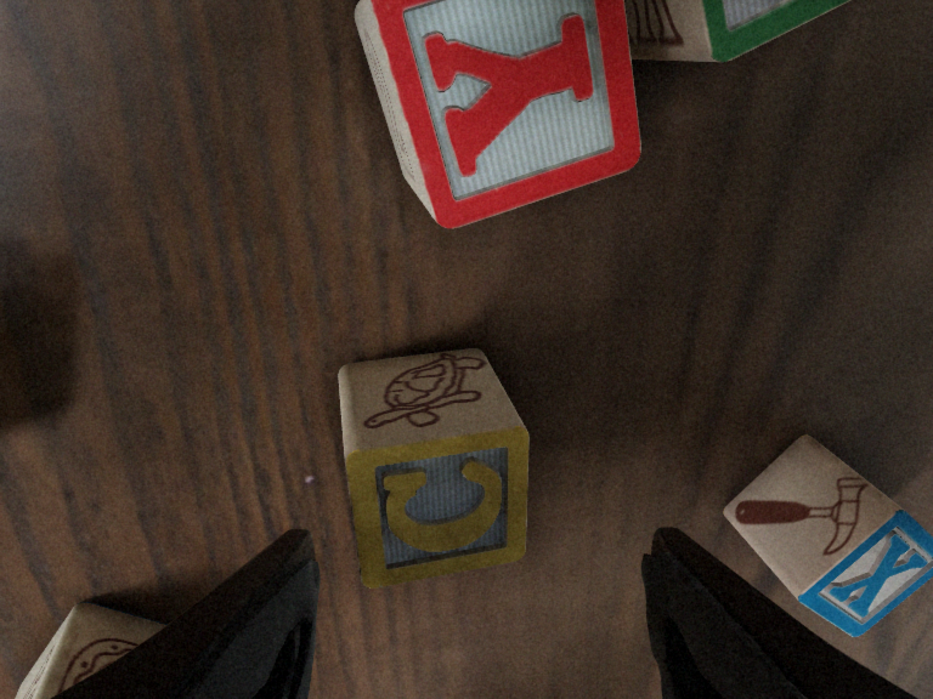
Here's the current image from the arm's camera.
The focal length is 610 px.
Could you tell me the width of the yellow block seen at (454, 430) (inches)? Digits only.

1

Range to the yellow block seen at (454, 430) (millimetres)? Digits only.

97

